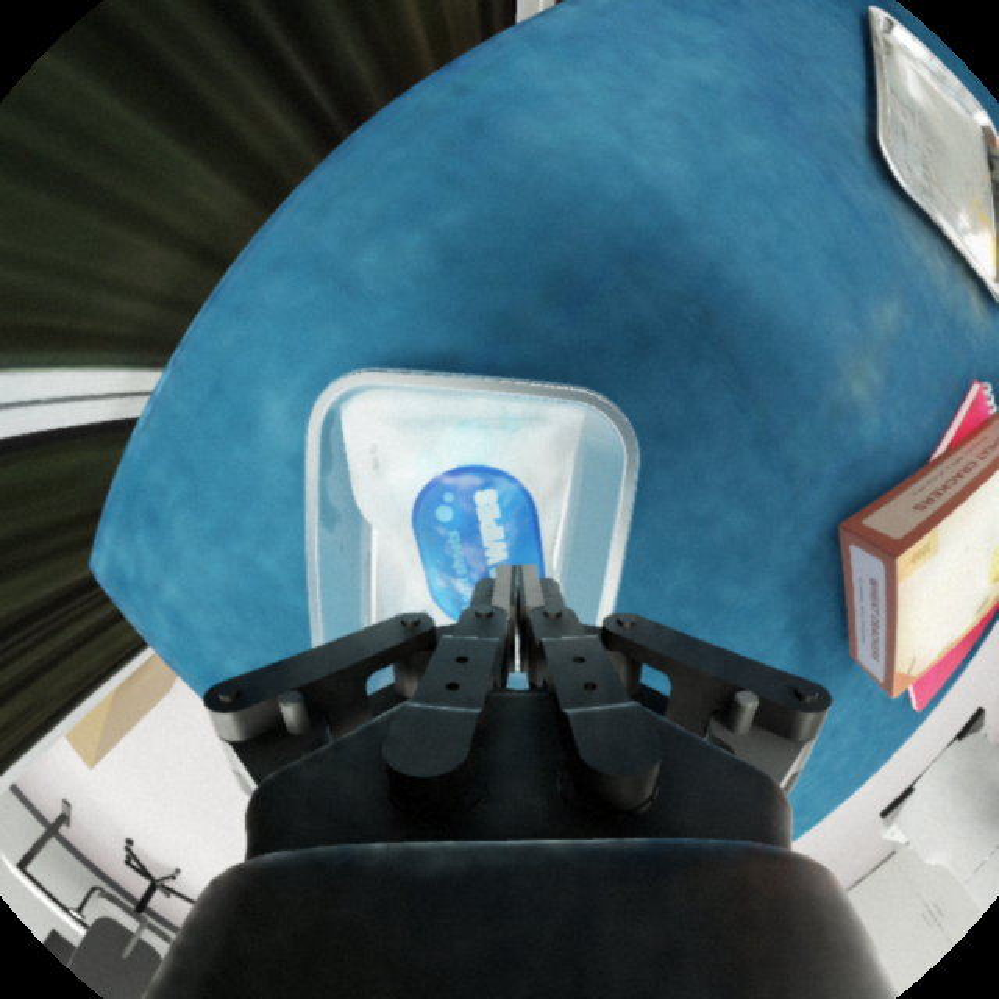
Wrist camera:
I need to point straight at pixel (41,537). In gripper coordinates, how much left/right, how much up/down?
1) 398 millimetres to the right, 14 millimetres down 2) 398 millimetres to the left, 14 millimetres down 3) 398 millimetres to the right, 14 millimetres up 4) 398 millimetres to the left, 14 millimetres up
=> 2
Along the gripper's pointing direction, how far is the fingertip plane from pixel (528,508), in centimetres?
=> 1.8 centimetres
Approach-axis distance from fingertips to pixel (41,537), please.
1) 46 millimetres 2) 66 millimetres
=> 2
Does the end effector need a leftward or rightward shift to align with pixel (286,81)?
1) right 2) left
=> 2
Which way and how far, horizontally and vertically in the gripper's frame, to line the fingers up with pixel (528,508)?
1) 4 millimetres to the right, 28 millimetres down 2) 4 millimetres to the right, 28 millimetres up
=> 2
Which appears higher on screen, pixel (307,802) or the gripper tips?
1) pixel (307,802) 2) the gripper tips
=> 2
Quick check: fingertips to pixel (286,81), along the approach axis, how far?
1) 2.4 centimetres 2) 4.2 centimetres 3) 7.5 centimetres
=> 3
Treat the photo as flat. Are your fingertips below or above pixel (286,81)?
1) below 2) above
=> 1
